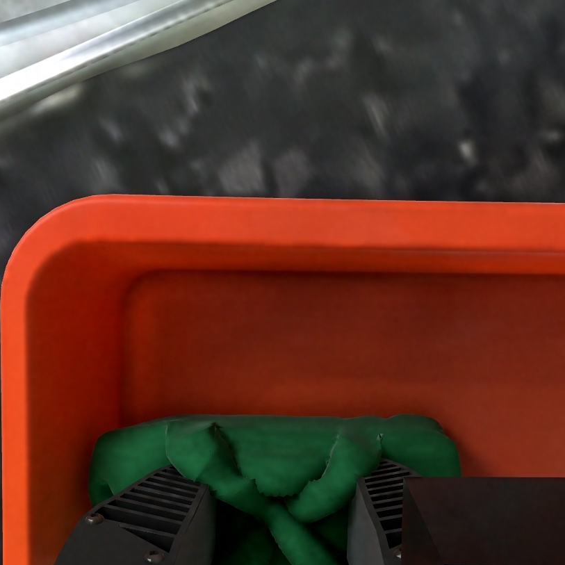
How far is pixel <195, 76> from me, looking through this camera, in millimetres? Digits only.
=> 242
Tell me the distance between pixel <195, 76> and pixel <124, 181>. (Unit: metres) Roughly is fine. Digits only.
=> 0.04
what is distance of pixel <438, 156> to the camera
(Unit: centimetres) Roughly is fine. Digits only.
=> 24
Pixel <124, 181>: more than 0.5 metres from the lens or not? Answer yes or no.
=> no
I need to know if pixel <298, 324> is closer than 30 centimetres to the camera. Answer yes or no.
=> yes
